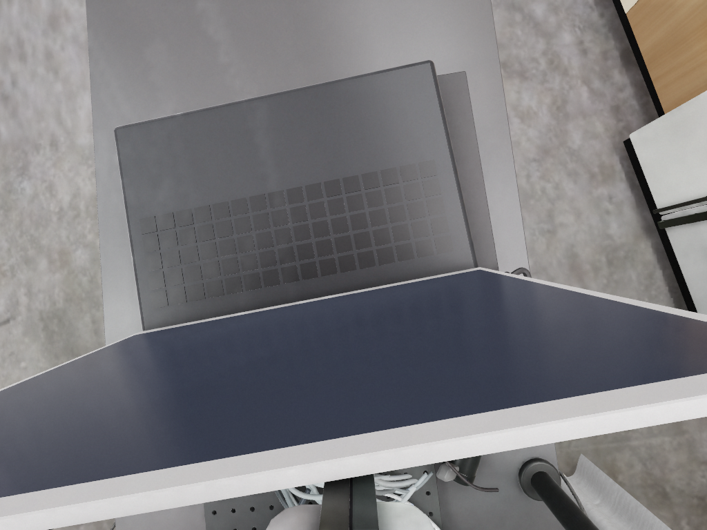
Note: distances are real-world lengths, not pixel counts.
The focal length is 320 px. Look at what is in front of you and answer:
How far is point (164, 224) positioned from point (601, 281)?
1499mm

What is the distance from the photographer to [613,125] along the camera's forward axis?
1.30m

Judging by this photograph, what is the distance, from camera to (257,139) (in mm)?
321

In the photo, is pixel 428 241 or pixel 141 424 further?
pixel 428 241

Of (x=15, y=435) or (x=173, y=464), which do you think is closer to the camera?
(x=173, y=464)

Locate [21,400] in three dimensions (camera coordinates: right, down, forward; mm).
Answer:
(-167, 68, 159)

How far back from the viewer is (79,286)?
1378 millimetres

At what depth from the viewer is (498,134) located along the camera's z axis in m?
0.45

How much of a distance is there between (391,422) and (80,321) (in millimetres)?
1761

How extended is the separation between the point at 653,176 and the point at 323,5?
4.332 feet

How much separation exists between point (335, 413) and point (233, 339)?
0.13 m

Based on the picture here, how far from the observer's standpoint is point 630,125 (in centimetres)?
129.2

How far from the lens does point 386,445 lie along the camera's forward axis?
0.07 meters

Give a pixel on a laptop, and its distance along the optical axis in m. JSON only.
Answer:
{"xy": [300, 215], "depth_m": 0.313}

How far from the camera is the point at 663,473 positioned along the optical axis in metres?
1.19

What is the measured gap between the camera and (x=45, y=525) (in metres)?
0.07

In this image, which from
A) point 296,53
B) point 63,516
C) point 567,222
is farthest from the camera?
point 567,222

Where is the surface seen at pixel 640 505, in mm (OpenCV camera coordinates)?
(835, 701, 924)
